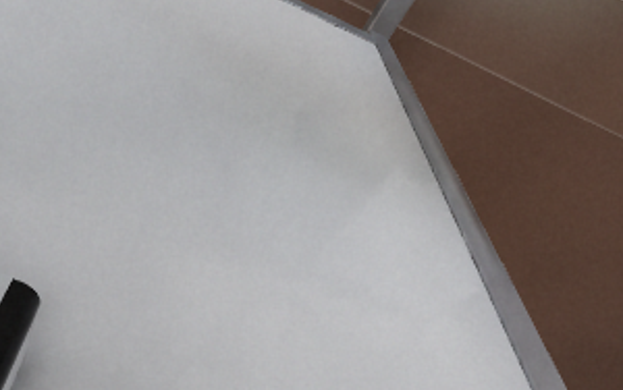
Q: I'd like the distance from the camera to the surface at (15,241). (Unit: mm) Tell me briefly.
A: Approximately 217 mm.
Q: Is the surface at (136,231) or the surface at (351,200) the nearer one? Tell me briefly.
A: The surface at (136,231), by the look of it.
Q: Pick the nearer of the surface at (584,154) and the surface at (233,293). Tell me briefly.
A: It looks like the surface at (233,293) is nearer.
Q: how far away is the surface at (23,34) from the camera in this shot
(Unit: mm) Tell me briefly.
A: 345 mm, roughly.
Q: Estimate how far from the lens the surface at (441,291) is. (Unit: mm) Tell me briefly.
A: About 370 mm from the camera.
